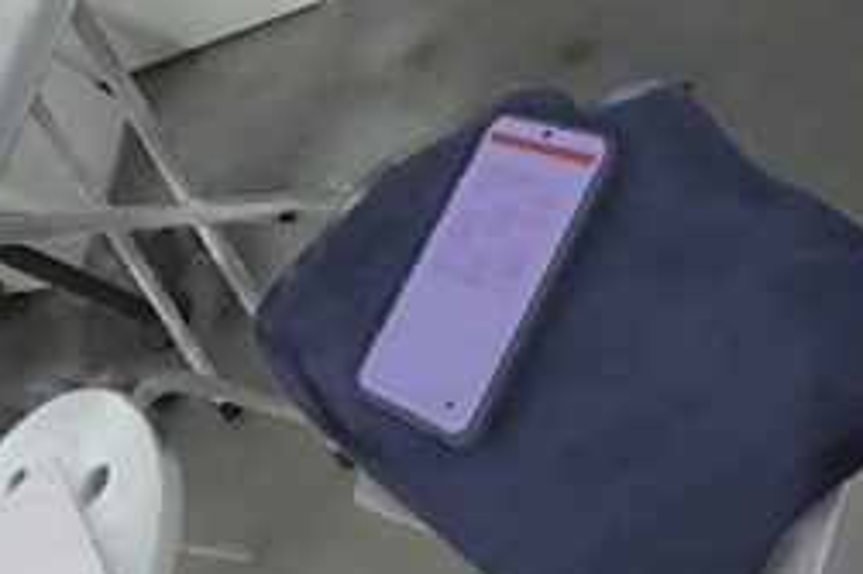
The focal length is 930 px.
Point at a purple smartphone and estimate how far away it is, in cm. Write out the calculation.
Location: (527, 197)
Edges: (411, 421), (560, 123)
Size in pixels = √((560 - 411)² + (421 - 123)²) = 333 px
Physical size ≈ 15.9 cm
Depth = focal length · physical size / size in pixels = 930 · 15.9 / 333 = 44.4 cm
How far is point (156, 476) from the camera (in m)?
0.80
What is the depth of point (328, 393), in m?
0.48
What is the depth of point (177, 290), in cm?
160.9
